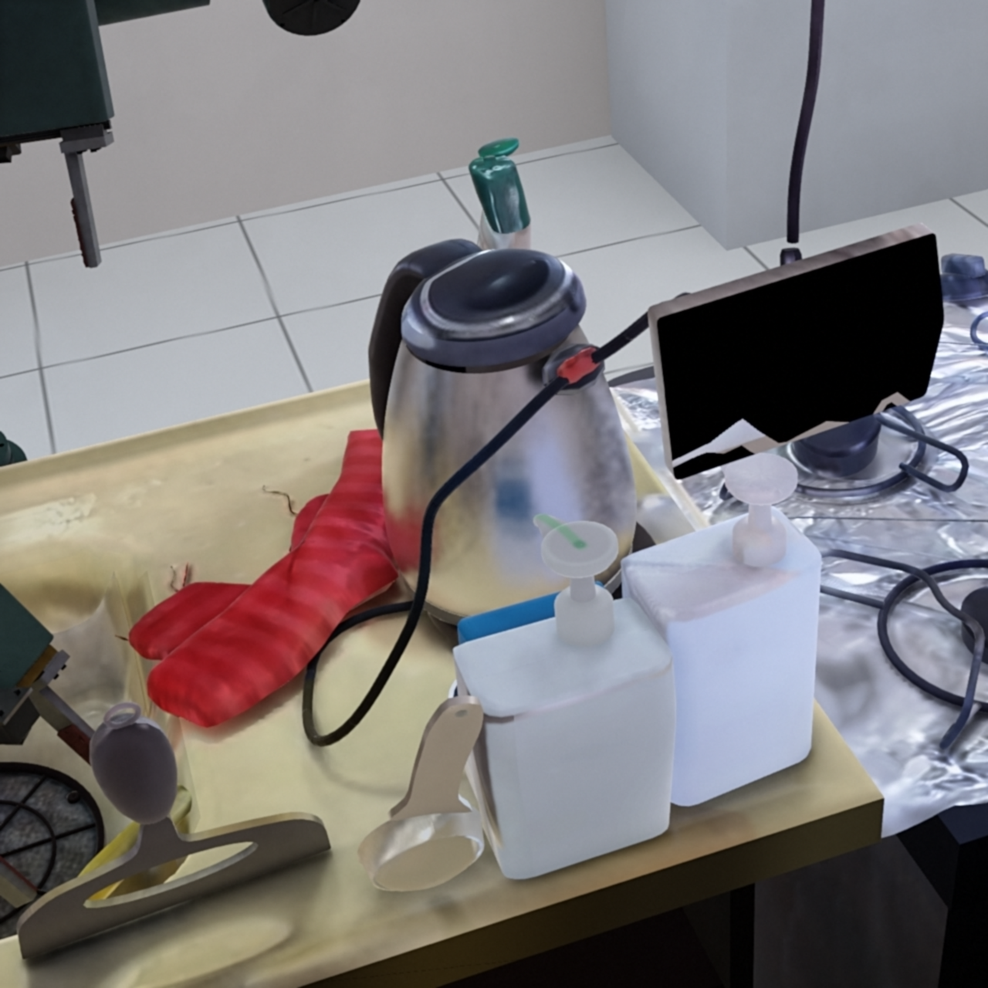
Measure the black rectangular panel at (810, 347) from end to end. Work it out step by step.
Actual size ≈ 12.4 cm
Edges: (657, 395), (943, 307)
Size in the image = sqrt((943 - 657)^2 + (395 - 307)^2) = 299 px
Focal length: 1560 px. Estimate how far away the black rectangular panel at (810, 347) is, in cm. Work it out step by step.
Distance from the camera = focal length * actual size / size in the image = 1560 * 12.4 / 299 = 64.7 cm
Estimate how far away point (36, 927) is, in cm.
76.1
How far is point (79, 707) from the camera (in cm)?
108.4
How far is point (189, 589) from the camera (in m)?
1.001
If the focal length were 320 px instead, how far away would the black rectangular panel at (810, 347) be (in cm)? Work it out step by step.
Distance from the camera = focal length * actual size / size in the image = 320 * 12.4 / 299 = 13.3 cm
